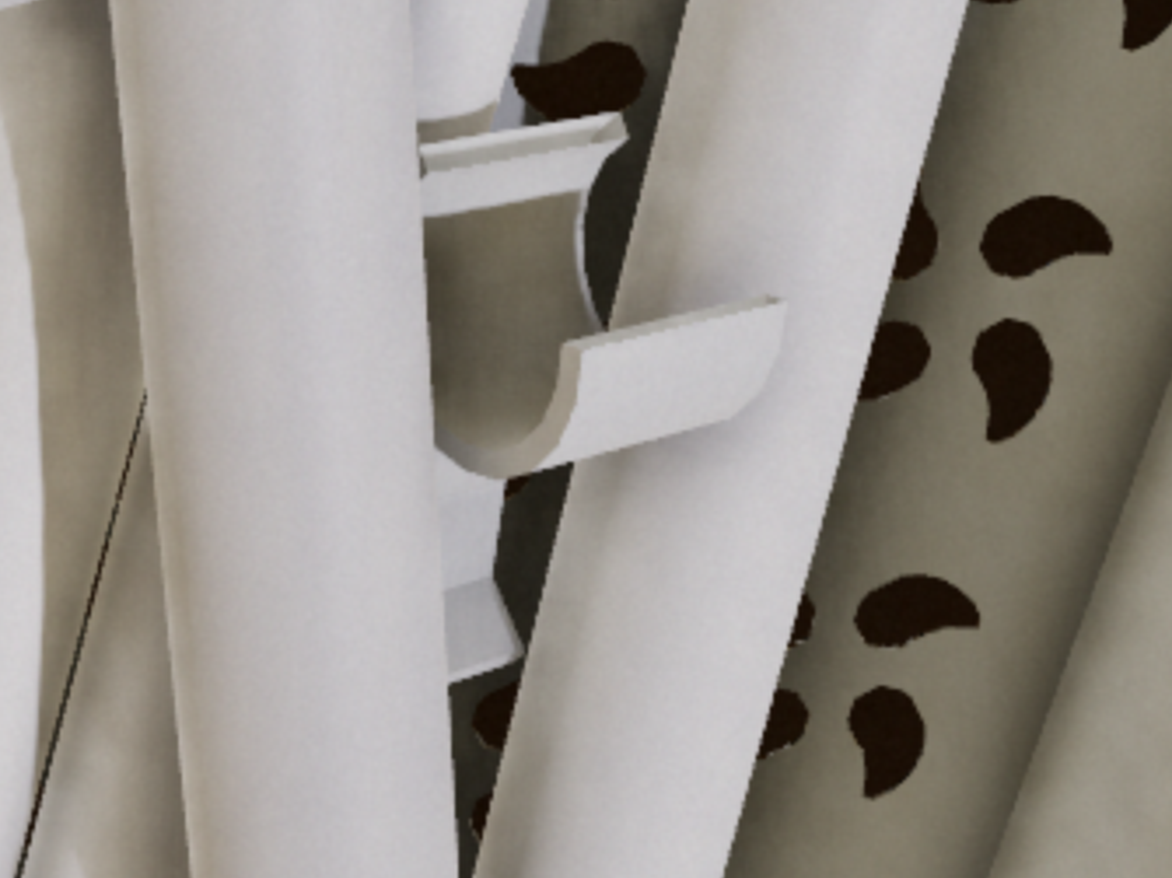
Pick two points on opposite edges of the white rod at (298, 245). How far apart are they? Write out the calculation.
Physical span: about 1.7 cm
Edge pixels: (133, 255), (423, 239)
Span in the image = sqrt((423 - 133)^2 + (255 - 239)^2) = 290 px
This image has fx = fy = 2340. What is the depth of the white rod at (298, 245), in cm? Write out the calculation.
Depth = focal length * physical span / span in the image = 2340 * 1.7 / 290 = 13.7 cm
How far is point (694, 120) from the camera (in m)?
0.149
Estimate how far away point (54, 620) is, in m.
0.158
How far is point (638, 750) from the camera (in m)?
0.157
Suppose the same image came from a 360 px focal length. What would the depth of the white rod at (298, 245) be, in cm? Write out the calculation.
Depth = focal length * physical span / span in the image = 360 * 1.7 / 290 = 2.1 cm
